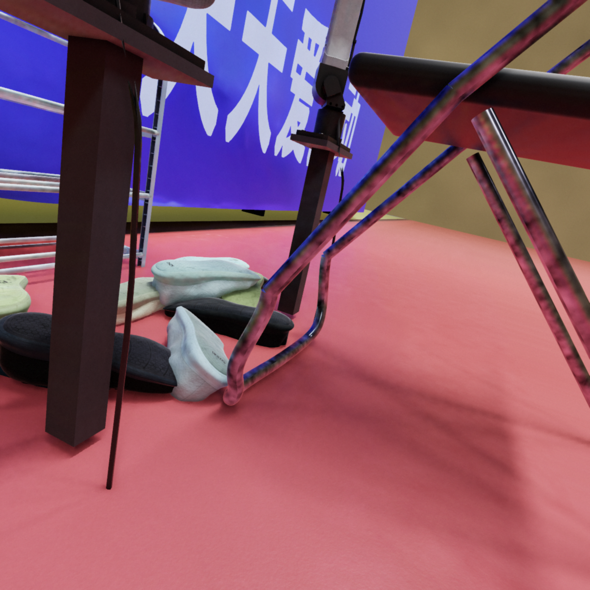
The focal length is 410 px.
**Question:** What's the distance from my viewpoint to the grey metal shoe rack near (149, 200) in cm?
**Answer:** approx. 111.9 cm

**Question:** Estimate how far the grey metal shoe rack near (149, 200) lies from the spot at (197, 202) in the physical scene. Answer in cm.
**Answer:** approx. 75.1 cm

**Question:** Need the farther of the spot at (94, 170) and the spot at (43, 362) from the camera.
**Answer:** the spot at (43, 362)

**Question:** Can you tell how much farther the camera is from the spot at (215, 51) than from the spot at (582, 48) in cm?
**Answer:** approx. 102.1 cm

**Question:** Between the spot at (21, 4) and the spot at (197, 202), what's closest to the camera?
**Answer:** the spot at (21, 4)

